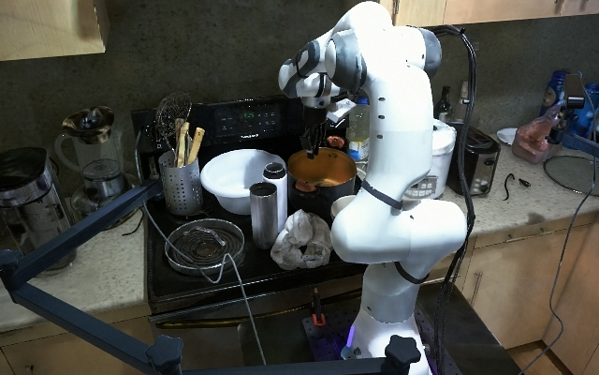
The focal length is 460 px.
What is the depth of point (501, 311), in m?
1.855
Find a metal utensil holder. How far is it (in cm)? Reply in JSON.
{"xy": [169, 196], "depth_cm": 144.1}
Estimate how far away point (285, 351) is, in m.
1.082
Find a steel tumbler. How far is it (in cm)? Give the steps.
Position in the image: (269, 227)
Edge pixels: (262, 182), (266, 249)
Size in the image = √((266 − 262)² + (249 − 182)²) = 67 px
Physical size ≈ 20.1 cm
Distance from the camera = focal length × physical size / size in the image = 460 × 20.1 / 67 = 138.0 cm
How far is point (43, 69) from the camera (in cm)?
143.7
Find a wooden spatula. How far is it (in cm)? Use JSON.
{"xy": [193, 154], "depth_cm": 140.4}
